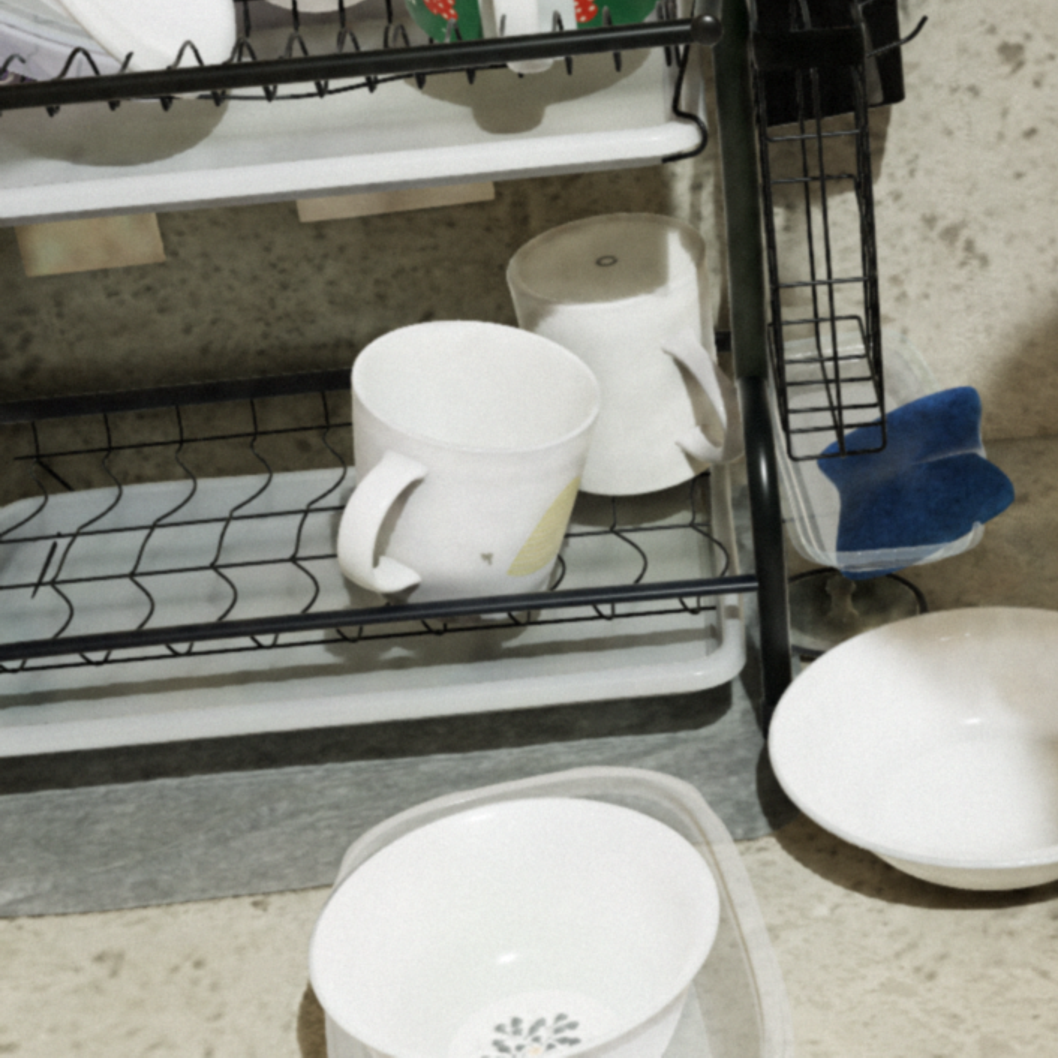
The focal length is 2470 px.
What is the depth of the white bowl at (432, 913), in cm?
91.1
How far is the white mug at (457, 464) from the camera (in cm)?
105.2
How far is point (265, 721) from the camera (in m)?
1.055
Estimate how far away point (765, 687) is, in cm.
108.0
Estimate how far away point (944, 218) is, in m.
1.259
